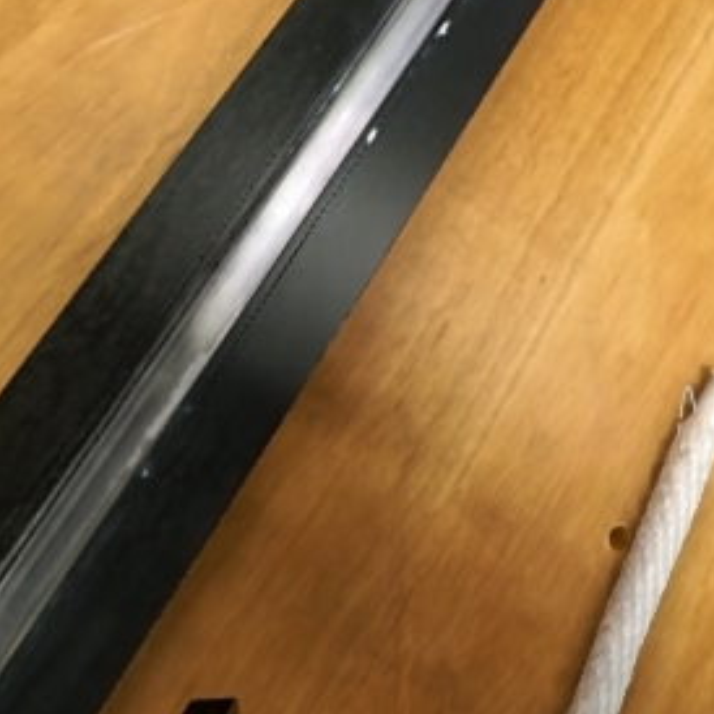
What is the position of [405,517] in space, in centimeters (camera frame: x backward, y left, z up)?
(-26.4, -2.3, -5.6)

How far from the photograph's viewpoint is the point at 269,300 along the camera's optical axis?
7.67 inches

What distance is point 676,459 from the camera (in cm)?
24.9

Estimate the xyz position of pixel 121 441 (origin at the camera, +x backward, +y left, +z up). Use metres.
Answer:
(-0.211, 0.063, -0.019)

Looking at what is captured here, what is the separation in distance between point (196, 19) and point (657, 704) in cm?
32.8

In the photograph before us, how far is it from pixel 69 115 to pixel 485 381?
18.8 cm

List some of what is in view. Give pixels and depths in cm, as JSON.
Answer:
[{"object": "long black grooved rail", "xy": [162, 347], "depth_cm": 20.0}, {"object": "white rope", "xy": [689, 478], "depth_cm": 24.5}]

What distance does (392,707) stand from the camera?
274 mm

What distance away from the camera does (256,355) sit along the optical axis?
197mm

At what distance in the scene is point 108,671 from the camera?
210 millimetres

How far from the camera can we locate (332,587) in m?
0.268

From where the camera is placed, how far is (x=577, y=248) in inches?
9.79

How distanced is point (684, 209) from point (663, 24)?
0.287 ft

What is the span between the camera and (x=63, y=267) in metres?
0.250

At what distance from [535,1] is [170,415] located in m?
0.173
